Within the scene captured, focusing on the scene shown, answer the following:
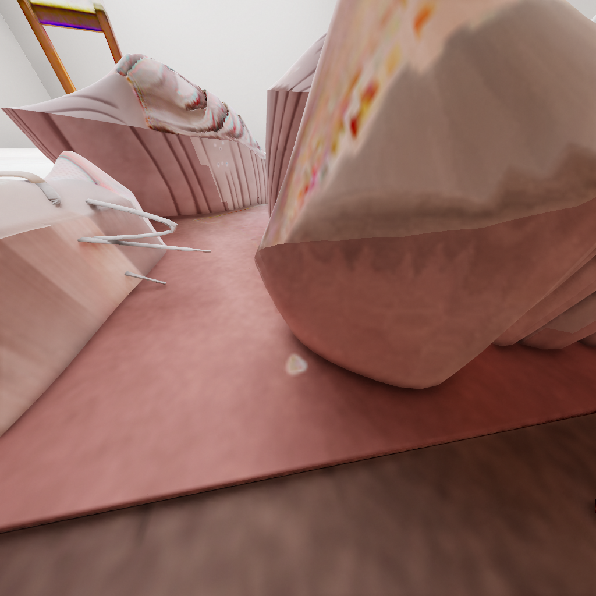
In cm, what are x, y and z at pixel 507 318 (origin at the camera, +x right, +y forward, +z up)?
(7.0, 6.0, -0.7)

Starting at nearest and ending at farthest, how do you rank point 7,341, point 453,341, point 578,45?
1. point 578,45
2. point 453,341
3. point 7,341

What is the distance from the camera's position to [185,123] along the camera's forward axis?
0.264 metres

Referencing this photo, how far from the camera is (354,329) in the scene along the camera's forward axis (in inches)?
3.05

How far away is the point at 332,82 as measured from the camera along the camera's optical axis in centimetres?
4.7

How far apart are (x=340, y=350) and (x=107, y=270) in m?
0.203

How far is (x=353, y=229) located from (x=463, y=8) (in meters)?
0.045

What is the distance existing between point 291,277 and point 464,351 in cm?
7.7

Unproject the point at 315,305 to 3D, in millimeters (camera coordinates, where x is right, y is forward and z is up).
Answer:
(7, 77, -3)

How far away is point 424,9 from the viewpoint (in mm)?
36

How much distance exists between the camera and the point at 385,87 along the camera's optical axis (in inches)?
1.60

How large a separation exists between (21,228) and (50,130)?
25.3 centimetres

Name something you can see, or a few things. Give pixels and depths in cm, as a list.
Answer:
- white shoelace [167, 247]: 16.1 cm
- wooden stool [90, 13]: 60.2 cm

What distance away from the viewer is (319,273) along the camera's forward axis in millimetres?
62

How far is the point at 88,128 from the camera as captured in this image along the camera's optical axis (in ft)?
0.721

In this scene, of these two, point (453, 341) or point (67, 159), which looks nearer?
point (453, 341)

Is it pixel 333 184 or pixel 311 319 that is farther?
pixel 311 319

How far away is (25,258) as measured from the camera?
0.102 metres
